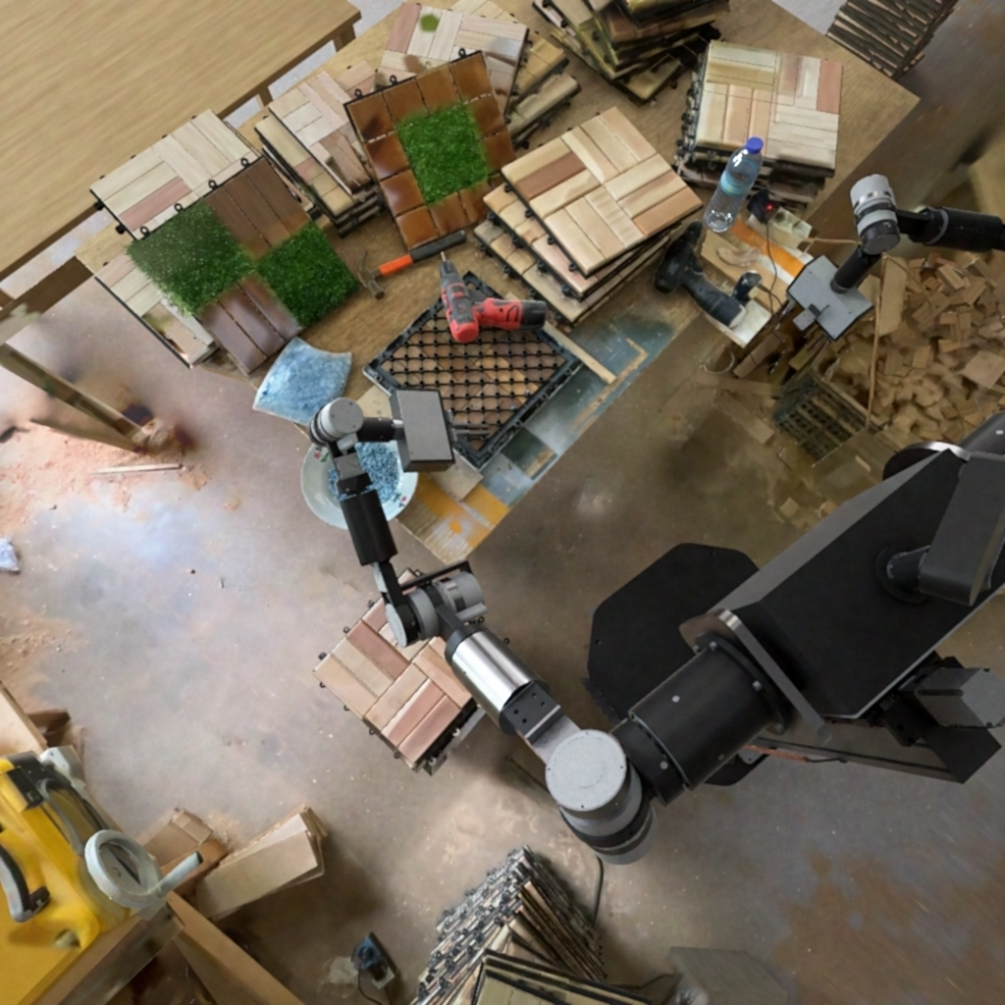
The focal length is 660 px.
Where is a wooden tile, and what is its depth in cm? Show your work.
Location: (572, 191)
Edges: (539, 225), (658, 153)
Size in the image = sqrt((658 - 539)^2 + (225 - 153)^2) = 139 px
Real size ≈ 29.2 cm
Depth = focal length * real size / size in the image = 660 * 29.2 / 139 = 138.6 cm
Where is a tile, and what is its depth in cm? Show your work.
Location: (790, 100)
Edges: (699, 97), (839, 120)
Size in the image = sqrt((839 - 699)^2 + (120 - 97)^2) = 142 px
Real size ≈ 29.1 cm
Depth = focal length * real size / size in the image = 660 * 29.1 / 142 = 135.3 cm
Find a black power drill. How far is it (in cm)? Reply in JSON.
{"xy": [670, 272], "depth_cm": 135.1}
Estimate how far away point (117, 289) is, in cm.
130.8
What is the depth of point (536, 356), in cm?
131.6
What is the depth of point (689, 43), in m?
1.546
